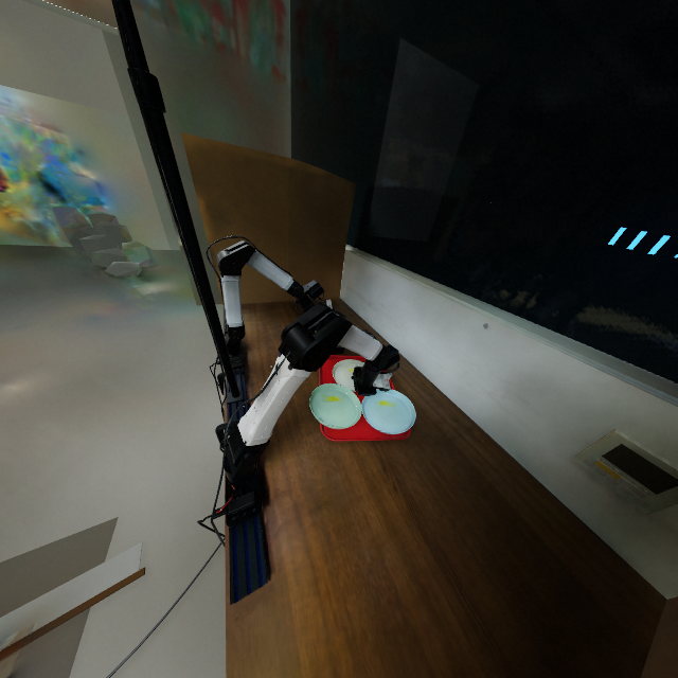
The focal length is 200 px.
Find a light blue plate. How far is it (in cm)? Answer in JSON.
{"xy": [384, 411], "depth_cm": 70.8}
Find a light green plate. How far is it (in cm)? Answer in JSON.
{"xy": [334, 406], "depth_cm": 69.8}
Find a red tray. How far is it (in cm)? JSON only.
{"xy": [369, 433], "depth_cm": 64.1}
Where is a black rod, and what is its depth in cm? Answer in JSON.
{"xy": [143, 114], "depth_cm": 28.6}
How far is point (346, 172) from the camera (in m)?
1.324
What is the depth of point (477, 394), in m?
0.712
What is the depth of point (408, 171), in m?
0.888
